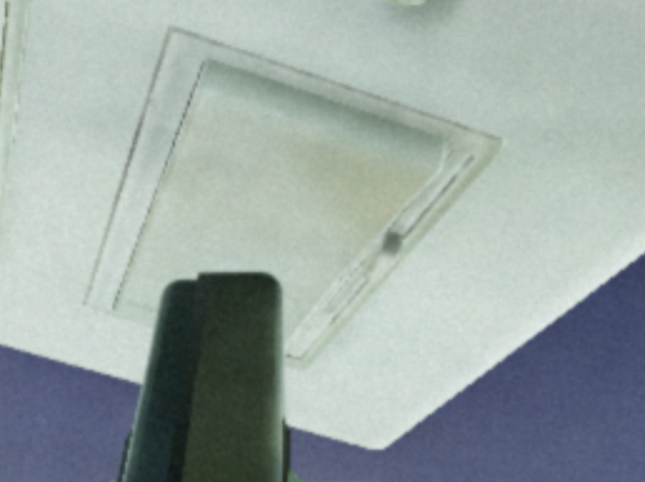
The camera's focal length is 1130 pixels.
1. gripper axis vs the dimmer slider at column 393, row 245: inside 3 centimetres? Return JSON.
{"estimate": true}
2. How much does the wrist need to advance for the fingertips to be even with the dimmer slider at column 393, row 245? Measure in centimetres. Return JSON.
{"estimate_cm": 2.3}
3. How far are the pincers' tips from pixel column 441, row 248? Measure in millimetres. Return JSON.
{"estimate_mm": 34}
